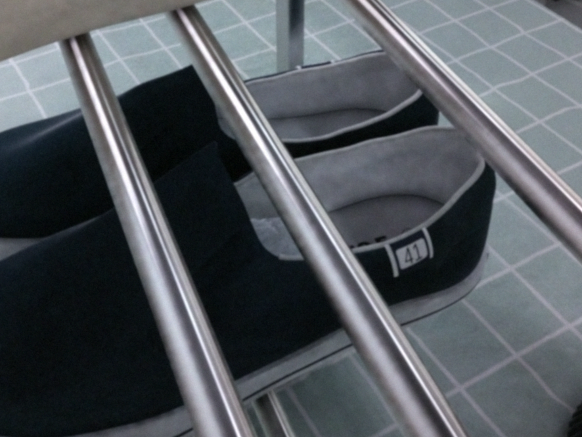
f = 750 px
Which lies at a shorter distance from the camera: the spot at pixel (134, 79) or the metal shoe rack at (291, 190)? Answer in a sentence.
In the depth comparison of the spot at pixel (134, 79) and the metal shoe rack at (291, 190), the closer one is the metal shoe rack at (291, 190).
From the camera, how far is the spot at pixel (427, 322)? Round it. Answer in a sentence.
The estimated depth of the spot at pixel (427, 322) from the camera is 17 in.
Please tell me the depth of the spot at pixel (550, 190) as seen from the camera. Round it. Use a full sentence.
The distance between the camera and the spot at pixel (550, 190) comes out to 8 in.
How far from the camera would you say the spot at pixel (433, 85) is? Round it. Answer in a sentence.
The camera is separated from the spot at pixel (433, 85) by 9 in.
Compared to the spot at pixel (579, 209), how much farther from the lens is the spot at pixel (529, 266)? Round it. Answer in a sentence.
With the spot at pixel (579, 209) set to zero depth, the spot at pixel (529, 266) sits at 11 in.
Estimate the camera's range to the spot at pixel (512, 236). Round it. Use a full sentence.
The distance between the camera and the spot at pixel (512, 236) comes out to 19 in.
